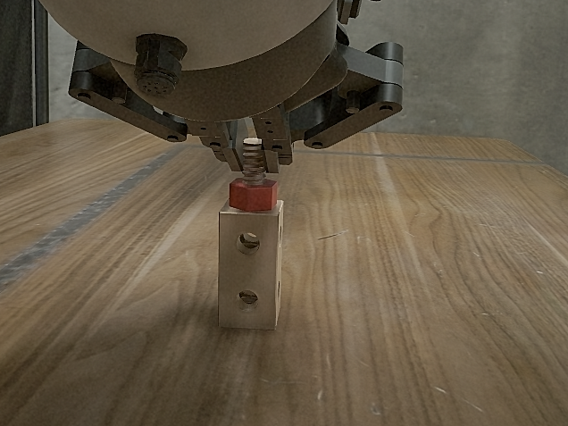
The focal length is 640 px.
The distance between the lens and the wooden block at [240, 273] is 12.7 in.
Pixel [490, 90] appears at a camera distance of 40.8 in.
The estimated distance from pixel [490, 90] to the wooden block at [240, 273] is 32.7 in.
